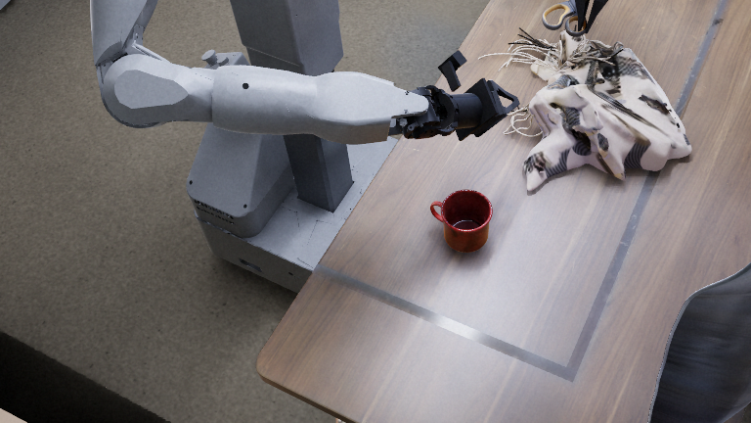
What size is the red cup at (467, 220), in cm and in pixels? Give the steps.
Real size ≈ 11.2 cm
Opposite edges: (453, 191), (480, 247)
Apparent size = √((480 - 453)² + (247 - 191)²) = 62 px
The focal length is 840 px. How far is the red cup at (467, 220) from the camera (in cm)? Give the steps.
Depth = focal length × real size / apparent size = 840 × 11.2 / 62 = 151.7 cm
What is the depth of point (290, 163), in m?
2.257
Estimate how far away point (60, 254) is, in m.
2.643
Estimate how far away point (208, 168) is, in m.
2.286
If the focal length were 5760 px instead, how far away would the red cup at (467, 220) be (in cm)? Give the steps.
Depth = focal length × real size / apparent size = 5760 × 11.2 / 62 = 1040.5 cm
